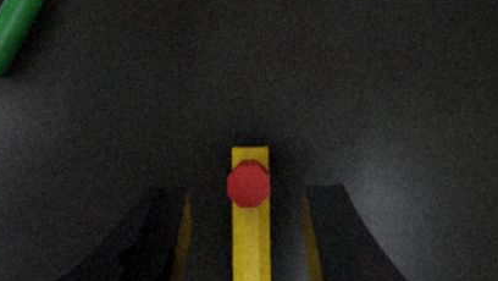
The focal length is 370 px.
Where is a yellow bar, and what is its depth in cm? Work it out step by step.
Location: (252, 213)
Edge pixels: (233, 231), (269, 231)
Size in the image = 269 - 233 = 36 px
Real size: about 1.7 cm
Distance from the camera = focal length * real size / size in the image = 370 * 1.7 / 36 = 17.5 cm
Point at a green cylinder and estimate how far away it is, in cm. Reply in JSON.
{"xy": [17, 23], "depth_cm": 17.8}
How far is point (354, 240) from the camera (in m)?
0.104
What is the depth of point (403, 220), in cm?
18.1
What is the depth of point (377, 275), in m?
0.093
